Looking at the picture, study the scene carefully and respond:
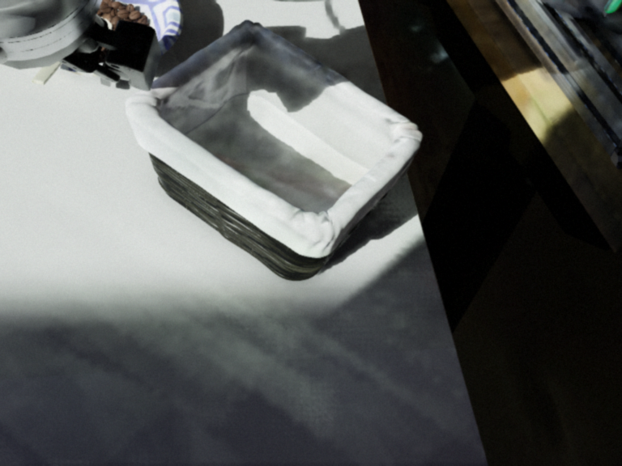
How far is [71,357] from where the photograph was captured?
1.764 ft

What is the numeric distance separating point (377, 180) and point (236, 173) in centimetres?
10.2

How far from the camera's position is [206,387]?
540 mm

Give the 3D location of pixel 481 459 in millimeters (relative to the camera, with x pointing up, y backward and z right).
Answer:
(-161, -540, 121)

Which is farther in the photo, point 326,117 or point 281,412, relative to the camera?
point 326,117

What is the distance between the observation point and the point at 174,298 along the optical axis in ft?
1.894

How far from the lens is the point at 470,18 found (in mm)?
853

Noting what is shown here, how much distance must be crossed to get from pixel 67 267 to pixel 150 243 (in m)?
0.063

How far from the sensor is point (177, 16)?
0.703 metres

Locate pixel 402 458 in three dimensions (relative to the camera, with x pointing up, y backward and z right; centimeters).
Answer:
(-15.7, -53.2, 6.4)

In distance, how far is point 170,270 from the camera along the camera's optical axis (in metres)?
0.590

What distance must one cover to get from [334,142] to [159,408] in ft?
0.859

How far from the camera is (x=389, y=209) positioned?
661 millimetres

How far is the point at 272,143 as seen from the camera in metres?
0.654

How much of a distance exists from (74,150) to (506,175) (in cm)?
57.3

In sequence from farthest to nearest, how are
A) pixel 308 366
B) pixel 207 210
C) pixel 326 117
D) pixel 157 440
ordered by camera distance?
pixel 326 117, pixel 207 210, pixel 308 366, pixel 157 440

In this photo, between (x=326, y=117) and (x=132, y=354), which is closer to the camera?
(x=132, y=354)

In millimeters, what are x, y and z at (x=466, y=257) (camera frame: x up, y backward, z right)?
(-37, -1142, 233)

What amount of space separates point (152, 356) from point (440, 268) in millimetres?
756

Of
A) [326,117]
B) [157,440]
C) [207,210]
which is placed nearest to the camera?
[157,440]

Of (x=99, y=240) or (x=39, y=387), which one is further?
(x=99, y=240)

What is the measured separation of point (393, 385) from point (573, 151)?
0.322 meters

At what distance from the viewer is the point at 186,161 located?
554 mm
